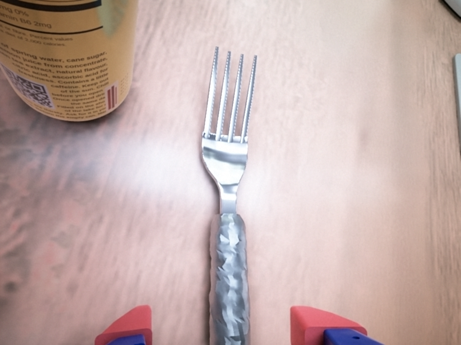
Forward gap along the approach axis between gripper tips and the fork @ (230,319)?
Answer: 4.2 centimetres
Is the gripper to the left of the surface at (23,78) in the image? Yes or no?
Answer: no
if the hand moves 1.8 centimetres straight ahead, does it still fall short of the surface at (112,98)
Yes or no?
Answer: yes
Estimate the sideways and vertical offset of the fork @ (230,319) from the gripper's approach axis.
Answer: 0.5 centimetres to the left / 1.6 centimetres down
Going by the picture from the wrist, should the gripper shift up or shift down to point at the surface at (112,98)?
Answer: up
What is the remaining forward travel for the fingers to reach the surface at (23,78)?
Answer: 1.1 centimetres
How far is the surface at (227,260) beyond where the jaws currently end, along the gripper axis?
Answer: 4.7 centimetres
